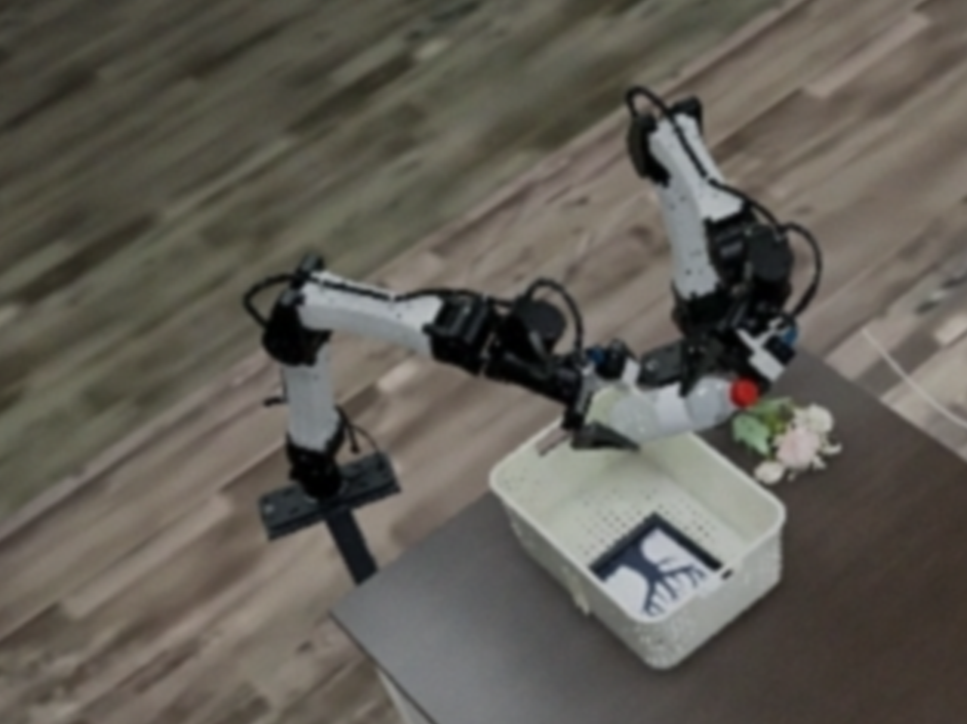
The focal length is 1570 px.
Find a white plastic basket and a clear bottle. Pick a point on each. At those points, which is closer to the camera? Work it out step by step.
White plastic basket: pixel (737, 512), depth: about 217.8 cm
Clear bottle: pixel (657, 405), depth: about 196.7 cm
Compare the depths: 196.7 < 217.8
Closer: clear bottle
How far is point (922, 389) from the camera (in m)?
3.346
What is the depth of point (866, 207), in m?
3.712
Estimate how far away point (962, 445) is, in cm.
323.9
